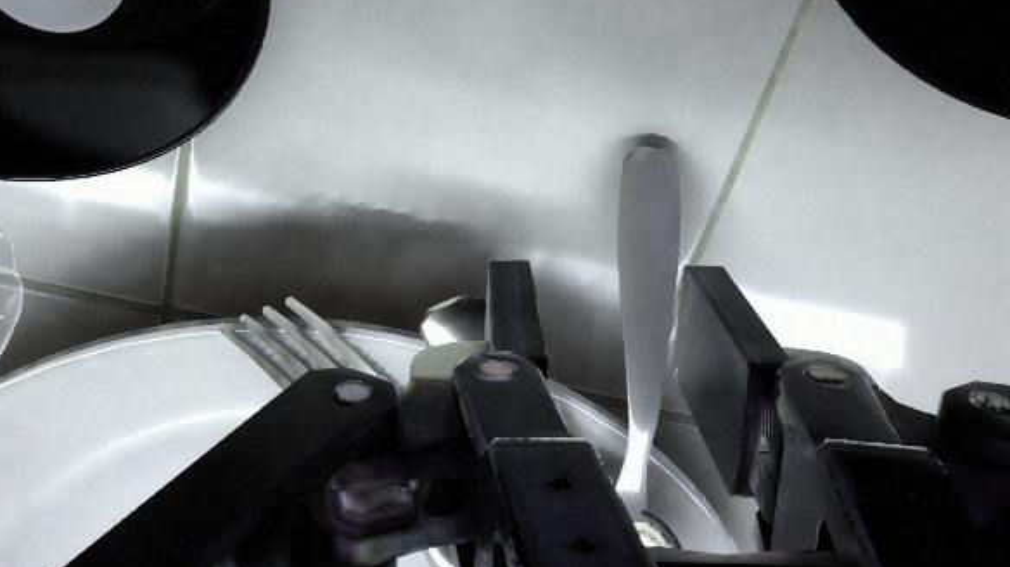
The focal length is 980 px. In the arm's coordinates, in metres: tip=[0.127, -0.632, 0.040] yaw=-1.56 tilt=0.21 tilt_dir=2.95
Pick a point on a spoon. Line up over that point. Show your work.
Spoon: at (647, 277)
Going straight down, the gripper lands at: (584, 200)
Offset right in the image ≈ 0.012 m
Offset up in the image ≈ -0.007 m
Image right, in the arm's axes = (cos(yaw), sin(yaw)) = (cos(-1.56), sin(-1.56)) = (0.011, -1.000)
Image up, in the arm's axes = (-sin(yaw), cos(yaw)) = (1.000, 0.011)
Move = offset right · image right + offset up · image up = 0.012 · (0.011, -1.000) + (-0.007) · (1.000, 0.011) = (-0.007, -0.012) m
Goal = tip + move = (0.127, -0.632) + (-0.007, -0.012) = (0.120, -0.644) m
Length of the move = √((-0.007)² + (-0.012)²) = 0.014 m
Lined up before the move (within 0.02 m)? 0.014 < 0.02, so yes
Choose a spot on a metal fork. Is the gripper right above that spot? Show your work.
Metal fork: at (360, 363)
Going straight down, the gripper lands at: (584, 200)
Offset right in the image ≈ -0.045 m
Offset up in the image ≈ -0.028 m
Image right, in the arm's axes = (cos(yaw), sin(yaw)) = (cos(-1.56), sin(-1.56)) = (0.011, -1.000)
Image up, in the arm's axes = (-sin(yaw), cos(yaw)) = (1.000, 0.011)
Move = offset right · image right + offset up · image up = -0.045 · (0.011, -1.000) + (-0.028) · (1.000, 0.011) = (-0.028, 0.045) m
Goal = tip + move = (0.127, -0.632) + (-0.028, 0.045) = (0.099, -0.587) m
Length of the move = √((-0.028)² + 0.045²) = 0.053 m
Lined up (within 0.02 m)? 0.053 ≥ 0.02, so no
